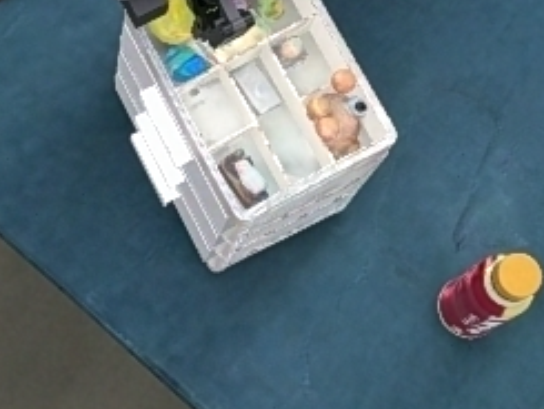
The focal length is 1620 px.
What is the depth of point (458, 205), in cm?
150.8
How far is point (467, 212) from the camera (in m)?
1.51
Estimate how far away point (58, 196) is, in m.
1.49
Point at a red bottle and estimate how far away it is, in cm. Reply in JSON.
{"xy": [462, 301], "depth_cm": 139.2}
